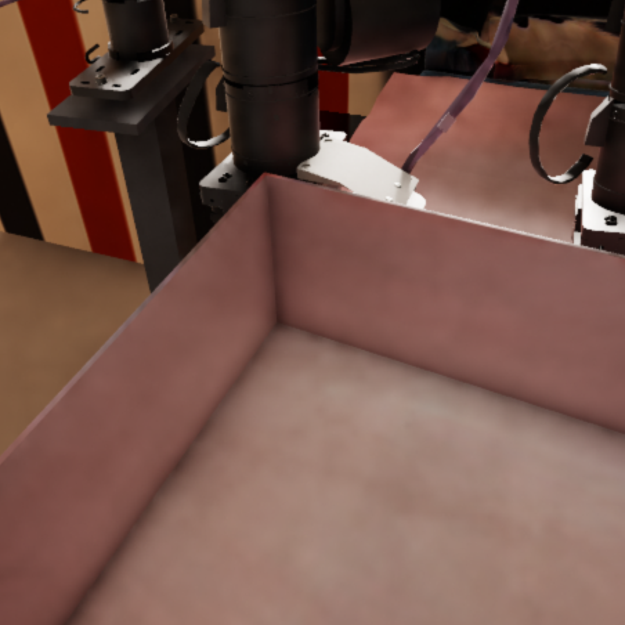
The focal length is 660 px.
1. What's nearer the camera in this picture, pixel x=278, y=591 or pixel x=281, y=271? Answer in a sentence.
Pixel x=278, y=591 is in front.
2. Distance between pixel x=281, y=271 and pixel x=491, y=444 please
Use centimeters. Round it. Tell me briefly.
Approximately 16 centimetres.
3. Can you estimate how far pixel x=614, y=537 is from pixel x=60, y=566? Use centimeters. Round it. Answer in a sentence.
It comes to 26 centimetres.
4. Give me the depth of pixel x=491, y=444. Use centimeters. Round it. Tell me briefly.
Approximately 37 centimetres.
